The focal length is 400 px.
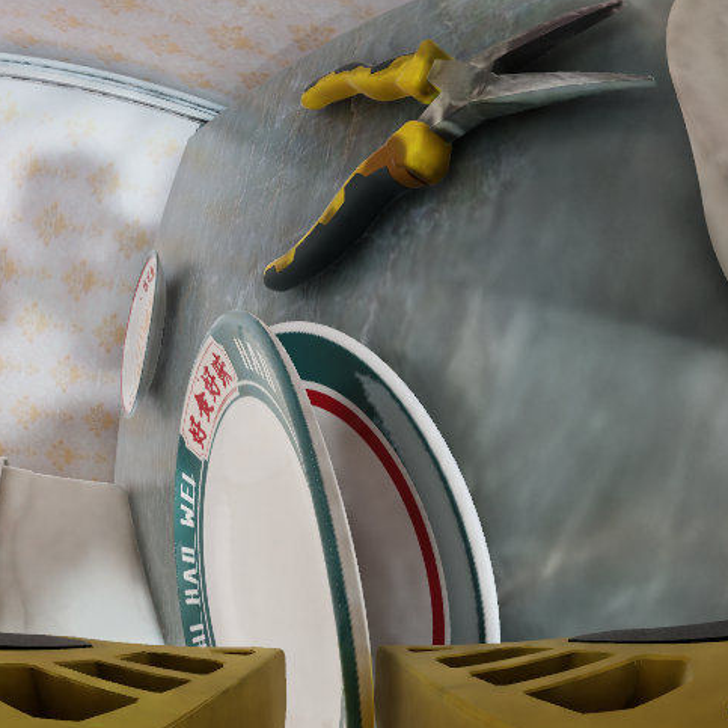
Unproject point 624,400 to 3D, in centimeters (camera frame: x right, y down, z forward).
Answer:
(5.2, 0.6, 6.8)

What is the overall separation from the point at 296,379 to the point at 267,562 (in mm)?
67

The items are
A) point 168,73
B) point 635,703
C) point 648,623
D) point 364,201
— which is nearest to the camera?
point 635,703

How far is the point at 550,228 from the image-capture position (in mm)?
85

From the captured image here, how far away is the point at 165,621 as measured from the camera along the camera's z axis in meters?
0.283

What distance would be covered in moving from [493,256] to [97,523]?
477 mm

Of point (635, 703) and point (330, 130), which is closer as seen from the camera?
point (635, 703)

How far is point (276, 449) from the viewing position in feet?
0.339

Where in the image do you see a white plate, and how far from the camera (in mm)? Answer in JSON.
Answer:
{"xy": [252, 578], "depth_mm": 115}

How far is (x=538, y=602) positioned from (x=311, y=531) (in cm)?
5.4

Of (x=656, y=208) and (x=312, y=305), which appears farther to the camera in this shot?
(x=312, y=305)

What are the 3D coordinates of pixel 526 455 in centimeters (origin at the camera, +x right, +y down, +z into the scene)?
(3.6, 2.0, 8.3)

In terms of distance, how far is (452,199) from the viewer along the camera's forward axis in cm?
10.9

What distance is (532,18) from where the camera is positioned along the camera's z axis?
89 millimetres

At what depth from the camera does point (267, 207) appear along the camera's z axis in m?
0.207

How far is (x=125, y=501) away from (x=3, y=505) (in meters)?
0.162

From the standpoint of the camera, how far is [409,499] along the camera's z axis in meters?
0.090

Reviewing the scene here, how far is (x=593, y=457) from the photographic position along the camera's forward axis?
7.1 centimetres
